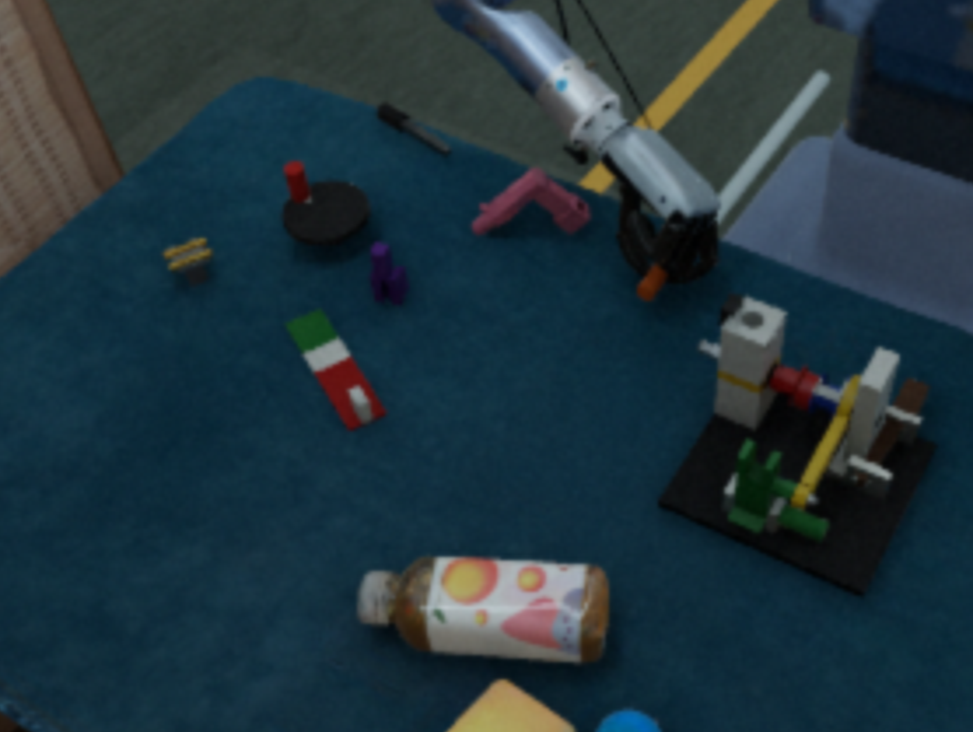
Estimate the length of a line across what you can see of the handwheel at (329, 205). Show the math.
Real size: about 8.3 cm
Endpoints: (287, 202), (370, 208)
Size in pixels = sqrt((370 - 287)^2 + (208 - 202)^2) = 83 px
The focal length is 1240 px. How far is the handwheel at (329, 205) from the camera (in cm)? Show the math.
Distance = focal length * real size / size in pixels = 1240 * 8.3 / 83 = 124.0 cm
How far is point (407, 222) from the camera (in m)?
1.229
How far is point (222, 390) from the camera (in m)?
1.100
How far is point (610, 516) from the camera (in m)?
1.003
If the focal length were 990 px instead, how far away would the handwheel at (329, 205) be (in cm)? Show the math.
Distance = focal length * real size / size in pixels = 990 * 8.3 / 83 = 99.0 cm
